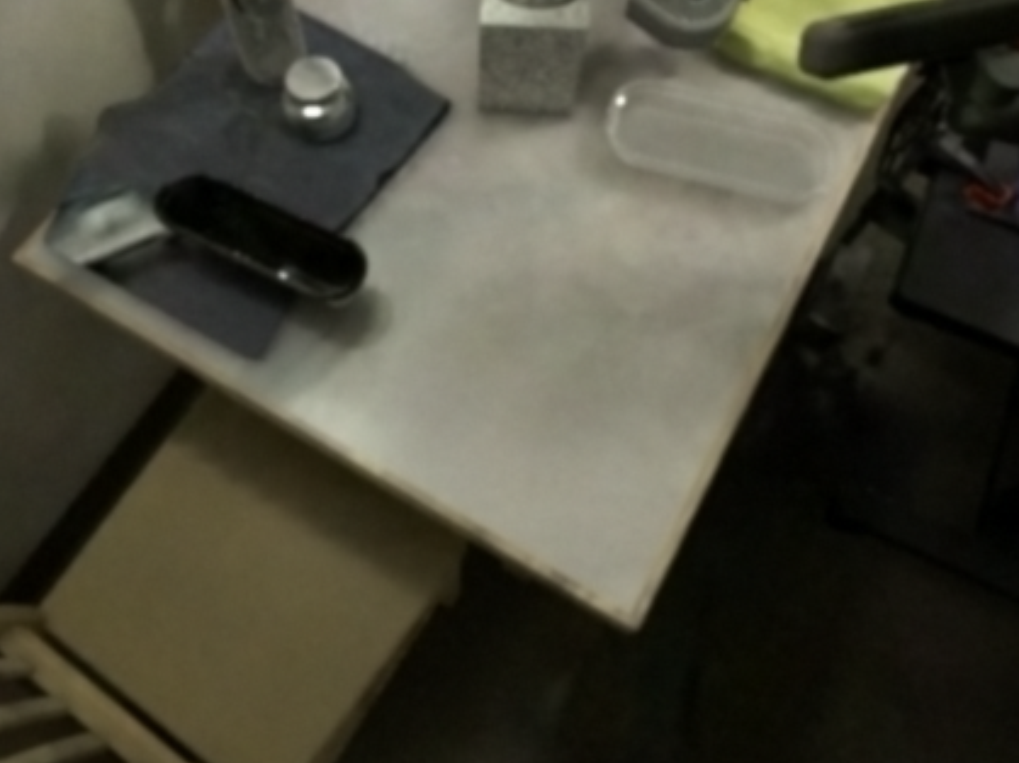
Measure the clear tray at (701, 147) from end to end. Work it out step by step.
Real size ≈ 25.4 cm
Edge pixels: (608, 115), (838, 167)
Apparent size = √((838 - 608)² + (167 - 115)²) = 236 px
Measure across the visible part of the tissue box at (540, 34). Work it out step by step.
Real size ≈ 11.0 cm
Edge pixels: (479, 29), (585, 39)
Apparent size = √((585 - 479)² + (39 - 29)²) = 106 px
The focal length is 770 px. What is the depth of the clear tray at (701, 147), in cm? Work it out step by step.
Distance from the camera = focal length × real size / apparent size = 770 × 25.4 / 236 = 82.9 cm
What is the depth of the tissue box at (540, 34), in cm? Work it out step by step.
Distance from the camera = focal length × real size / apparent size = 770 × 11.0 / 106 = 79.9 cm
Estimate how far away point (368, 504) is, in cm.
102.8
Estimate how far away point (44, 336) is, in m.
1.14
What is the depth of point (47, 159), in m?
0.99
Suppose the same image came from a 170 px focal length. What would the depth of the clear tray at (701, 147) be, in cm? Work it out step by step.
Distance from the camera = focal length × real size / apparent size = 170 × 25.4 / 236 = 18.3 cm
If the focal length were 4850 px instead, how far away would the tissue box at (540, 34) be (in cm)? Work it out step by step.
Distance from the camera = focal length × real size / apparent size = 4850 × 11.0 / 106 = 503.3 cm
